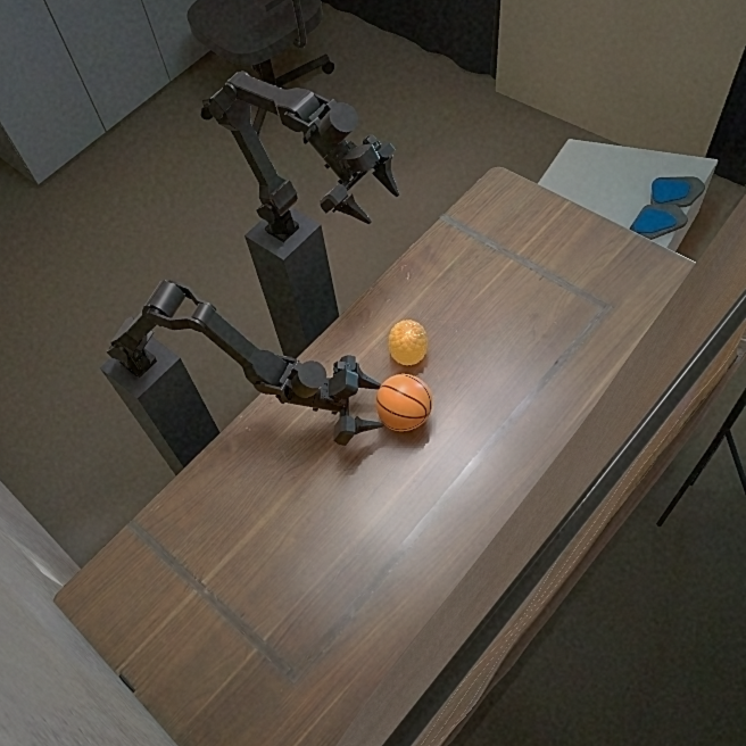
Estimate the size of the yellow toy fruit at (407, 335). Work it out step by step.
True span ~ 9.8 cm
Endpoints: (407, 320), (407, 365)
Apparent span = 365 - 320 = 45 px
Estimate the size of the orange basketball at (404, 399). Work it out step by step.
True span ~ 11.5 cm
Endpoints: (404, 374), (404, 430)
Apparent span = 430 - 374 = 56 px
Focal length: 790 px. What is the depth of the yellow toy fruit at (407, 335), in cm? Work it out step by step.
Depth = focal length * true span / apparent span = 790 * 9.8 / 45 = 172.0 cm
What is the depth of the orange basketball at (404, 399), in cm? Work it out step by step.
Depth = focal length * true span / apparent span = 790 * 11.5 / 56 = 162.2 cm
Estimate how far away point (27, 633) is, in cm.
117.8
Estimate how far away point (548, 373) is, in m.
1.685
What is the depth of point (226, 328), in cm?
152.7
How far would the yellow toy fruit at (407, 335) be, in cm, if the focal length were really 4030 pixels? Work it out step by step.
Depth = focal length * true span / apparent span = 4030 * 9.8 / 45 = 877.6 cm
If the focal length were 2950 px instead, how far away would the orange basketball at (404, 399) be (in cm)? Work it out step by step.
Depth = focal length * true span / apparent span = 2950 * 11.5 / 56 = 605.8 cm
